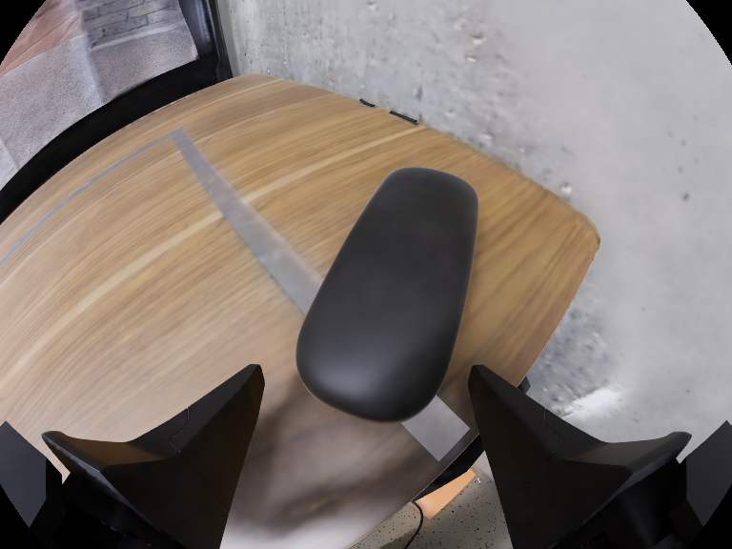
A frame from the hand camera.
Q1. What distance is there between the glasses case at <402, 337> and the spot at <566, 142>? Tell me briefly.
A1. Close to 223 mm.

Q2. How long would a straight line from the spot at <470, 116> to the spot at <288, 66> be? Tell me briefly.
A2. Approximately 389 mm.

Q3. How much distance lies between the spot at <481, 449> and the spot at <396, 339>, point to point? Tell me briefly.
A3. 96 mm

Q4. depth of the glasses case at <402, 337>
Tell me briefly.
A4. About 104 mm from the camera.

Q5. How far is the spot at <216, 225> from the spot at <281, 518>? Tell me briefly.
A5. 190 mm or so.

